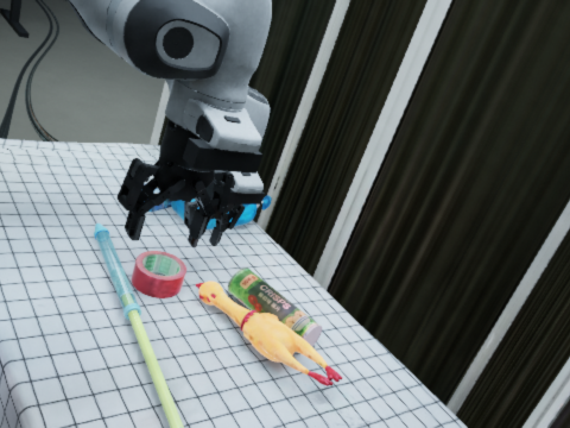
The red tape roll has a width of 9.8 cm.
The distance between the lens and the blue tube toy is 87.7 cm.
